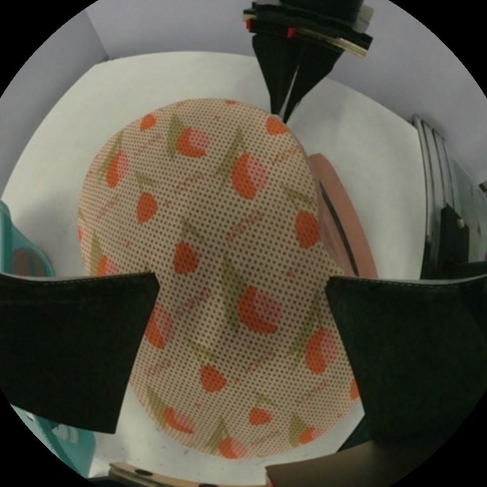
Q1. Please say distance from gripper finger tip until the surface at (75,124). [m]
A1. I estimate 0.346 m.

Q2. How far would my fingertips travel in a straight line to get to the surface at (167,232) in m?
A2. Roughly 0.057 m.

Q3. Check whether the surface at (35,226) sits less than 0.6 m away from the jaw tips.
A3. yep

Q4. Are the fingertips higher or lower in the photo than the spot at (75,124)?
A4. The fingertips are lower in the photo.

